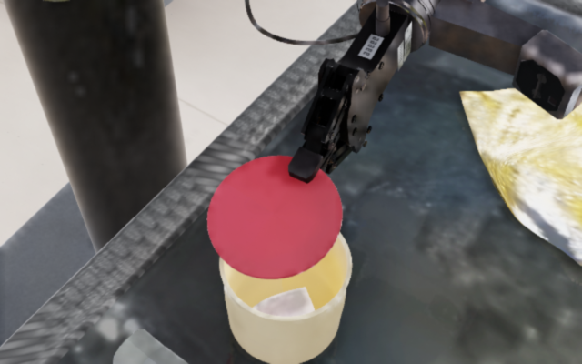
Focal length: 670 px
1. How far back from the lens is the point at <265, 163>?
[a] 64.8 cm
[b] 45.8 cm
b
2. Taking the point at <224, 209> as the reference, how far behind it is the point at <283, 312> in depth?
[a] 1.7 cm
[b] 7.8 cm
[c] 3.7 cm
b
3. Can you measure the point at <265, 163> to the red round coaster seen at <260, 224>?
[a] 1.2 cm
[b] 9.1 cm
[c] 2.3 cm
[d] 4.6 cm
d
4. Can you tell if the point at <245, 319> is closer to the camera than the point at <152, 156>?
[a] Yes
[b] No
a
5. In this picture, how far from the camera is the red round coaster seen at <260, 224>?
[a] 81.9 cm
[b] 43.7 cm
b
